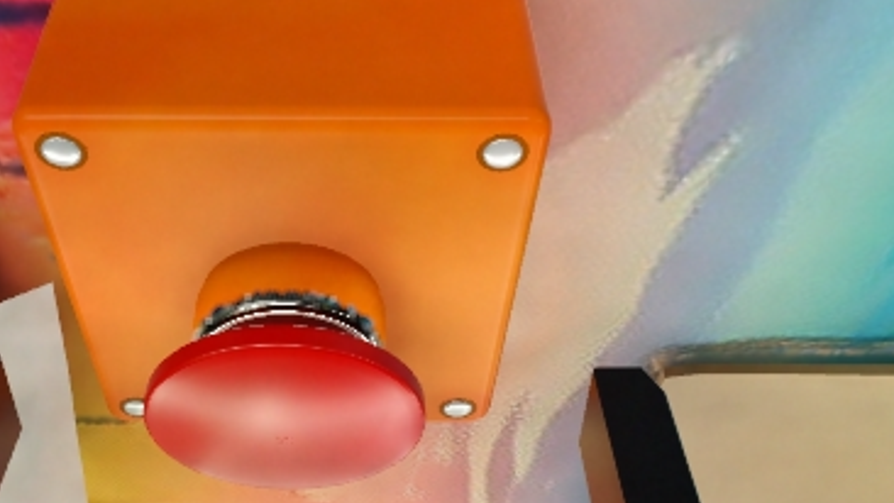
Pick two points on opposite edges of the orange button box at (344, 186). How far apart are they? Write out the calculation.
Real span ≈ 7.0 cm
Opposite edges: (32, 186), (539, 186)
Span in pixels = 539 - 32 = 507 px
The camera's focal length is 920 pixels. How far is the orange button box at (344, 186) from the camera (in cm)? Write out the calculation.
Distance from the camera = focal length × real span / span in pixels = 920 × 7.0 / 507 = 12.7 cm
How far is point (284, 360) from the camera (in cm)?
11.6
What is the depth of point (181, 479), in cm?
32.1
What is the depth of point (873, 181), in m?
0.21
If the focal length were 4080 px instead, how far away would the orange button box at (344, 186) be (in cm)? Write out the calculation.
Distance from the camera = focal length × real span / span in pixels = 4080 × 7.0 / 507 = 56.3 cm
